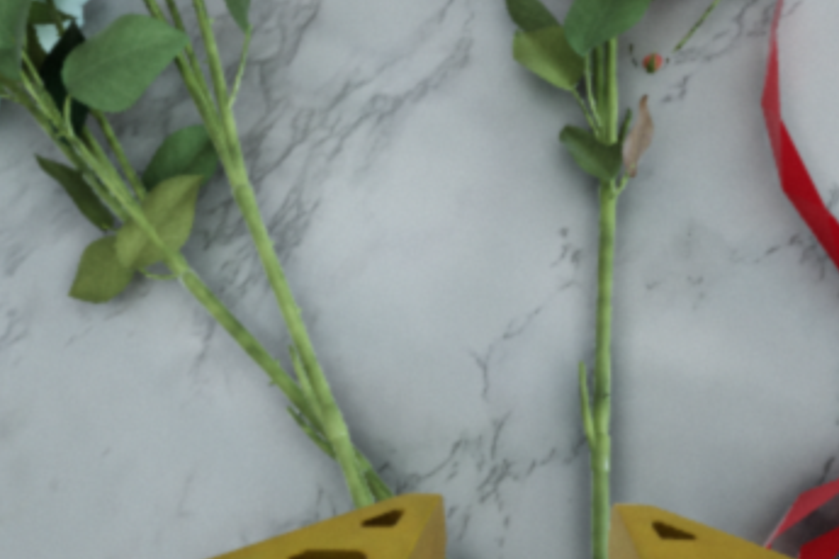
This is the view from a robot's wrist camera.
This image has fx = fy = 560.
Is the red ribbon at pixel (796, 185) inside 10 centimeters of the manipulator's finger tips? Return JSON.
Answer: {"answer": false}
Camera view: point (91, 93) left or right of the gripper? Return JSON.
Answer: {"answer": "left"}
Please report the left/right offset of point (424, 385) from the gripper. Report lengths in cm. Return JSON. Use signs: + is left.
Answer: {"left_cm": 3.5}
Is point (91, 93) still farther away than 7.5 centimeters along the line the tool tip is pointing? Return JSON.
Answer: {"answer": true}
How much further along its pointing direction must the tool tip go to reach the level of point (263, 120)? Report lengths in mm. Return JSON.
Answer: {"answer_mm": 172}
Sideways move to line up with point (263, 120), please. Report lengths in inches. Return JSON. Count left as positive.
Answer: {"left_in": 4.4}
